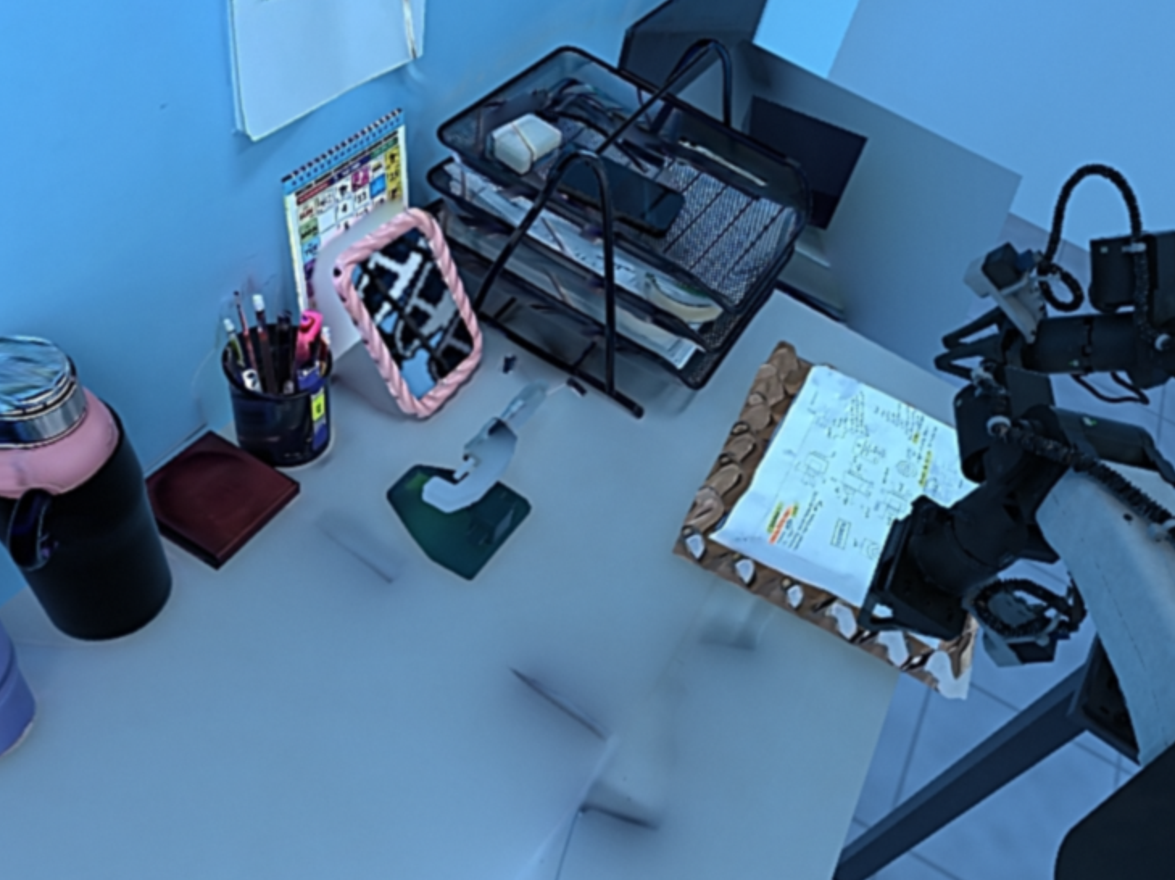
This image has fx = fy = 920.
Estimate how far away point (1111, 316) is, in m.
0.863
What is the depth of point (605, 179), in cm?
81.3
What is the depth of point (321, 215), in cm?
81.3
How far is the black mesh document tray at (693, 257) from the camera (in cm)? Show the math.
Real size ≈ 38.5 cm
Opposite edges: (527, 67), (718, 367)
Apparent size = sqrt((718 - 527)^2 + (367 - 67)^2) = 356 px
Depth = focal length * real size / apparent size = 920 * 38.5 / 356 = 99.5 cm
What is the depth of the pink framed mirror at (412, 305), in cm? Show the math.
Real size ≈ 17.7 cm
Opposite edges: (372, 232), (457, 386)
Apparent size = sqrt((457 - 372)^2 + (386 - 232)^2) = 176 px
Depth = focal length * real size / apparent size = 920 * 17.7 / 176 = 92.5 cm
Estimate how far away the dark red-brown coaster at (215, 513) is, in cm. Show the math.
Real size ≈ 10.3 cm
Opposite edges: (166, 539), (254, 456)
Apparent size = sqrt((254 - 166)^2 + (539 - 456)^2) = 121 px
Depth = focal length * real size / apparent size = 920 * 10.3 / 121 = 78.3 cm
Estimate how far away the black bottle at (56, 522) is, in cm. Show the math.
Real size ≈ 9.7 cm
Opposite edges: (5, 546), (144, 483)
Apparent size = sqrt((144 - 5)^2 + (546 - 483)^2) = 153 px
Depth = focal length * real size / apparent size = 920 * 9.7 / 153 = 58.3 cm
